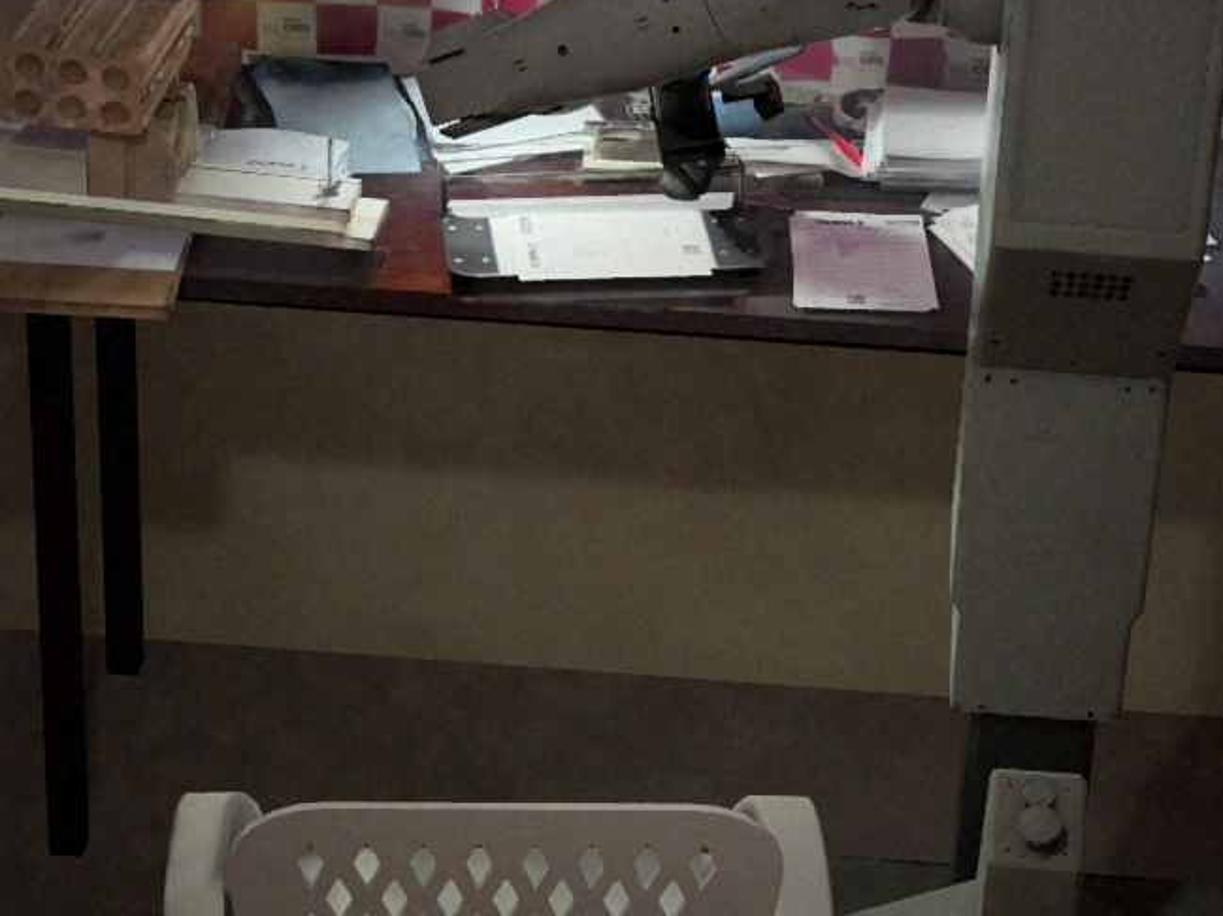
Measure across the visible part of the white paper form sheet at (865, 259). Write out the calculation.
True size ≈ 13.7 cm
Endpoints: (801, 259), (930, 261)
Size in the image = sqrt((930 - 801)^2 + (261 - 259)^2) = 129 px
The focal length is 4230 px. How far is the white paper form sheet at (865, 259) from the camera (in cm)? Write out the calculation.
Distance from the camera = focal length * true size / size in the image = 4230 * 13.7 / 129 = 449.2 cm
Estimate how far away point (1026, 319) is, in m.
3.764
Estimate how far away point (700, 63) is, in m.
3.805
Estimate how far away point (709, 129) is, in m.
4.421
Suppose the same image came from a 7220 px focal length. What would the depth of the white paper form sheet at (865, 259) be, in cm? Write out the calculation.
Distance from the camera = focal length * true size / size in the image = 7220 * 13.7 / 129 = 766.8 cm
